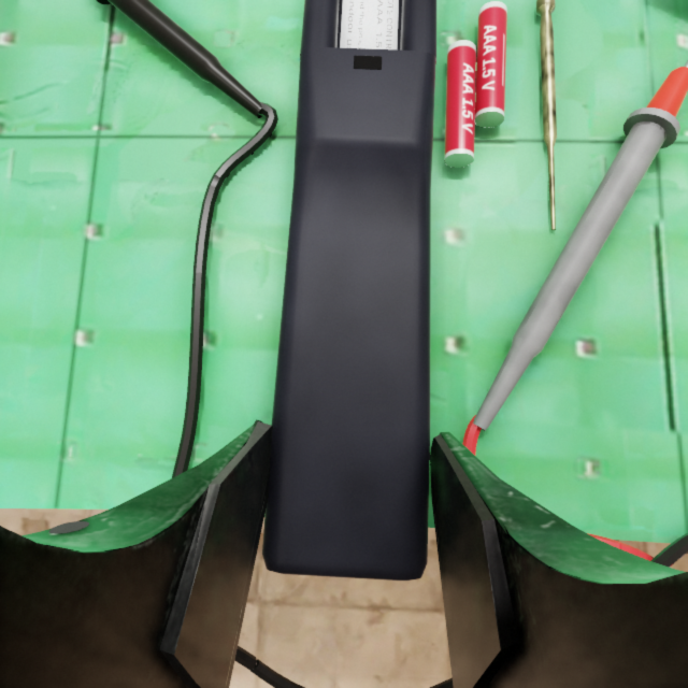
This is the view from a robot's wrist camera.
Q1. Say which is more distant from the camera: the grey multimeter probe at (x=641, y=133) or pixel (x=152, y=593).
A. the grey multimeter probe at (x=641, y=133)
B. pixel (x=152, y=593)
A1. A. the grey multimeter probe at (x=641, y=133)

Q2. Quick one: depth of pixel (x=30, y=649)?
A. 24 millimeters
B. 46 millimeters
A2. B. 46 millimeters

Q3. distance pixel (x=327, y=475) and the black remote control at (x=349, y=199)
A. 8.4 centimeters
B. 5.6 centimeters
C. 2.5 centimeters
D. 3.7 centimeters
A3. A. 8.4 centimeters

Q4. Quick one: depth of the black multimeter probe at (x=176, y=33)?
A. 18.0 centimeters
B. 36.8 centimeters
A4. A. 18.0 centimeters

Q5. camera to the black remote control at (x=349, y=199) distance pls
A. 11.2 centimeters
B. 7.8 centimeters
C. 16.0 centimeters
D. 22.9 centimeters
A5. C. 16.0 centimeters

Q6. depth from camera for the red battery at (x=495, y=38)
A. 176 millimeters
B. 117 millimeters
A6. A. 176 millimeters

